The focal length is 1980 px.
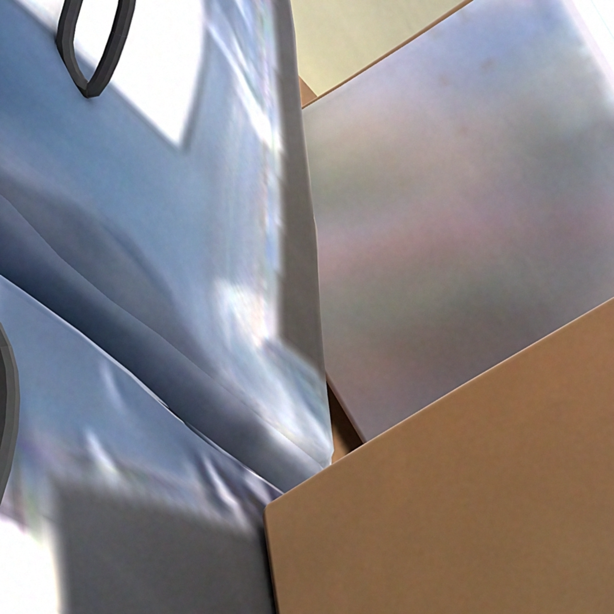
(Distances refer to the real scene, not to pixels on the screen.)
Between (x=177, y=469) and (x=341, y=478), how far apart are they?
0.038 metres

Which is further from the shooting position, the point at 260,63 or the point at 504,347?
the point at 504,347

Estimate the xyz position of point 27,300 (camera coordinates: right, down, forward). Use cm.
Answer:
(-6.0, -0.2, 42.6)

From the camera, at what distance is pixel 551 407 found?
0.427 meters

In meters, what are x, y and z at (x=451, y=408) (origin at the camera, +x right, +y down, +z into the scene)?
(0.033, 0.023, 0.446)

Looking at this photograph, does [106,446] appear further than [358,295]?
No

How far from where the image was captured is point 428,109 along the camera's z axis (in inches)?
25.09

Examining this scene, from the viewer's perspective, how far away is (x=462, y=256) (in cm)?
64.5

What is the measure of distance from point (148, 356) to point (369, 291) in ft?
0.651

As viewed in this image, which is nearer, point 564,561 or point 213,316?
point 564,561

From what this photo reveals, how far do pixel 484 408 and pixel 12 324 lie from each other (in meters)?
0.106

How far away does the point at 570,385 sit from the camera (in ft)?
1.400

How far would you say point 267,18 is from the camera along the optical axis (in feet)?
2.031

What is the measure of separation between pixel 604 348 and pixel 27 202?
13.0cm

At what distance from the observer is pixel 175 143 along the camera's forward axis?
0.524 metres

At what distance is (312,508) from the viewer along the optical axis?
0.459 meters

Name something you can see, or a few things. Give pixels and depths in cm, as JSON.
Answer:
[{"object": "power bank cable", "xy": [121, 21], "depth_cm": 48.3}]

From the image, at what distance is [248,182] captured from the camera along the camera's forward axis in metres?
0.553
